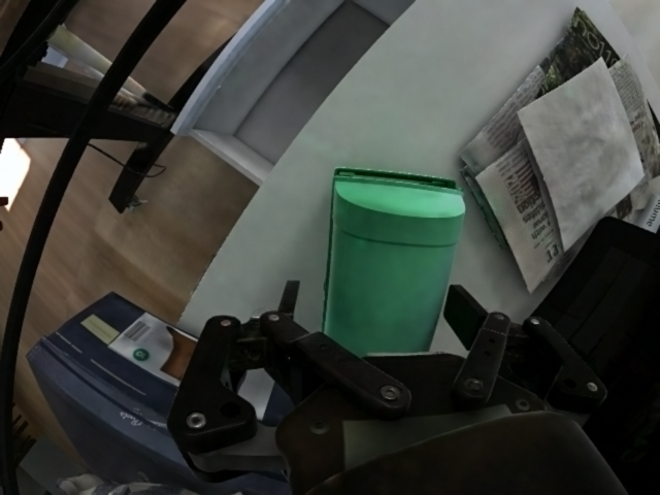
Prompt: distance between the point at (136,340) and the printed paper @ (489,144)? Answer in a sentence.
Response: It comes to 350mm.

Prompt: I want to know how far the white paper @ (560,140) is from the camera. Tell me briefly.
Response: Roughly 170mm from the viewpoint.

Prompt: Would you say the green storage box @ (382,226) or the dark box @ (150,356) is farther from the camera? Answer in a sentence.
Response: That would be the dark box.

Prompt: Find the real distance, not the image one, between the point at (150,130) and the green storage box @ (382,226). Tell me briefly.
Response: Approximately 664mm.

Prompt: Could you work out the distance between the dark box @ (150,356) and the white paper @ (560,140)? Tell me briefly.
Response: Just about 397mm.

